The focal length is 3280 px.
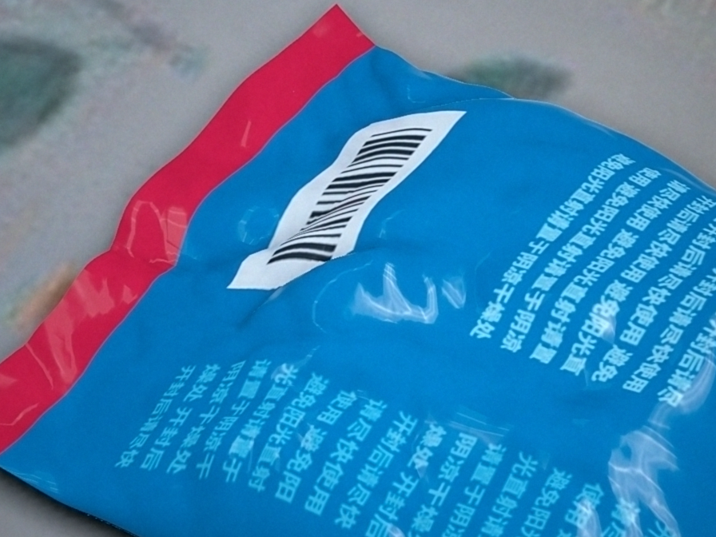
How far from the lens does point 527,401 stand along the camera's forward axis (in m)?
0.599

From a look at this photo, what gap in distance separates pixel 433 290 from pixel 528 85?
0.239 feet

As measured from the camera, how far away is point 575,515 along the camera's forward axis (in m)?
0.590

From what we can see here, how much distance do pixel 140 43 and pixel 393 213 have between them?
0.084m

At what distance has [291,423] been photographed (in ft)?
1.974

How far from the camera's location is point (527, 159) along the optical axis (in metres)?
0.628

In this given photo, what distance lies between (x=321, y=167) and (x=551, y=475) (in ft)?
0.287

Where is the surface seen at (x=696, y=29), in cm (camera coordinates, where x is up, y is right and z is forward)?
(4.9, 6.9, 67.3)

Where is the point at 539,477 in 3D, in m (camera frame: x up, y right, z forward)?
(-0.038, 0.033, 0.593)

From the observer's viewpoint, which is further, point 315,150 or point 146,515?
point 315,150

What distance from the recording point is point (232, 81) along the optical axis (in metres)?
0.671

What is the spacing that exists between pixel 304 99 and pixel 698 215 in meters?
0.086

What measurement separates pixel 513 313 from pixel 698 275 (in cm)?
3.6

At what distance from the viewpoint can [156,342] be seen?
62.4 cm

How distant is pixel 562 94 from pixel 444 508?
11.0 centimetres

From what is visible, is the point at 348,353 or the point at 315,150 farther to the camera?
the point at 315,150

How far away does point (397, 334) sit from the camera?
60.8 cm

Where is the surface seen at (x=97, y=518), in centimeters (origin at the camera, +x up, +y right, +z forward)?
(-4.7, -4.9, 61.2)

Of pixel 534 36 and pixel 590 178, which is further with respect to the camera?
pixel 534 36

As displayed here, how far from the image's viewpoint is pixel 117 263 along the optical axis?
2.096ft

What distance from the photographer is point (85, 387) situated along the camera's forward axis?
626 millimetres
